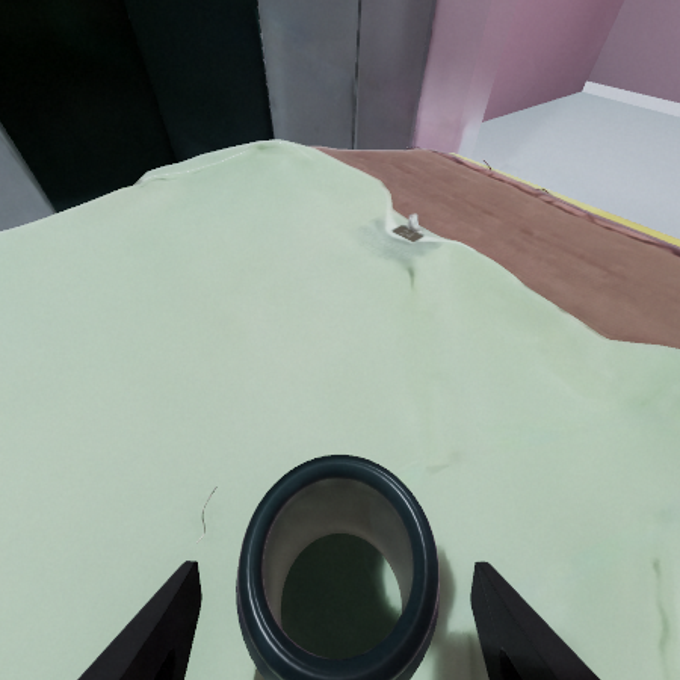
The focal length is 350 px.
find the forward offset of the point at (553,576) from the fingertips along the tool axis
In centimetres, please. 3.3 centimetres from the fingertips.
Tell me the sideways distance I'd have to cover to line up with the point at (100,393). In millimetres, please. That's 123 millimetres to the left.
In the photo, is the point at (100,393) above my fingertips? Yes.
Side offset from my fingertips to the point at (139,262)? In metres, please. Something like 0.143 metres to the left.
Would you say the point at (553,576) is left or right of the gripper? Right, judging by the image.
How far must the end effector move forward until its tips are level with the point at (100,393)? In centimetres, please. It's 9.8 centimetres.
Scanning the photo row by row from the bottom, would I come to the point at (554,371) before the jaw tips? No.
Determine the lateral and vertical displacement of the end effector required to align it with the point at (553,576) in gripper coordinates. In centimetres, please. The gripper should go 8.2 centimetres to the right and 4.4 centimetres down.
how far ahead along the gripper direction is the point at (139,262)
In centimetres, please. That'd be 19.0 centimetres.
